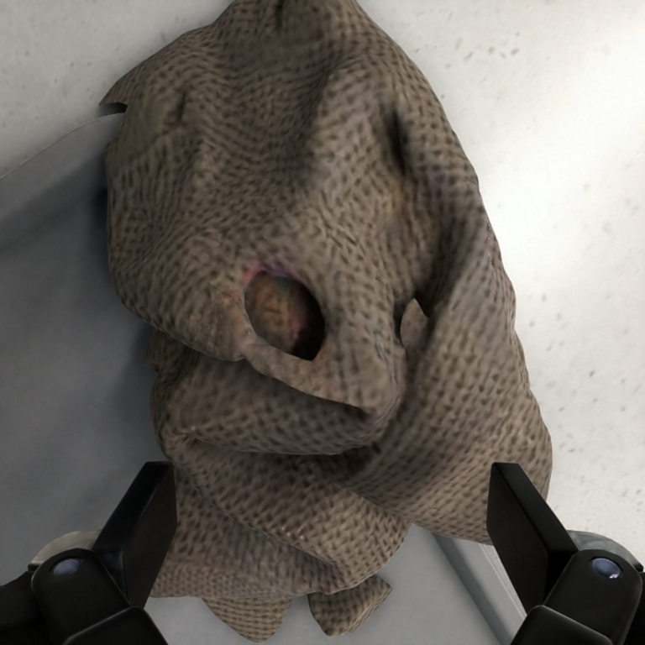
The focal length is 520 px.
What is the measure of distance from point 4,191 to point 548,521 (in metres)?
0.212

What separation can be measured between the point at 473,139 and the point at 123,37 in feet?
0.465

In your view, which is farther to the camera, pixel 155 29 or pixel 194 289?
pixel 155 29

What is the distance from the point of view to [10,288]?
0.225 metres

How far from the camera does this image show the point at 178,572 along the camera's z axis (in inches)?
8.86

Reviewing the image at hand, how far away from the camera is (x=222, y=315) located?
14.8cm

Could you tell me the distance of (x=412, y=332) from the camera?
0.519 ft

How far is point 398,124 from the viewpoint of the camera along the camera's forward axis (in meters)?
0.154

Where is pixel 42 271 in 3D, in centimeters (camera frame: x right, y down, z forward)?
(-12.0, -2.2, 22.3)

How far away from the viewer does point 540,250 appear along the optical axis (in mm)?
221

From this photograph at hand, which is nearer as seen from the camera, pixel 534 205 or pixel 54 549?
pixel 54 549

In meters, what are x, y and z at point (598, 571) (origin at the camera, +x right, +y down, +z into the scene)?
(0.051, 0.046, 0.096)

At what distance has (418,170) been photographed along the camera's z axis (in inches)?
6.11

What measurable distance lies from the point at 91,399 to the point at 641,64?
0.268 m

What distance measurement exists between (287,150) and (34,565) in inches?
4.96

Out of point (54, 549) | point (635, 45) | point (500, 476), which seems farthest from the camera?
point (635, 45)

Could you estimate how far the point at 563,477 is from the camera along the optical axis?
25.0 cm
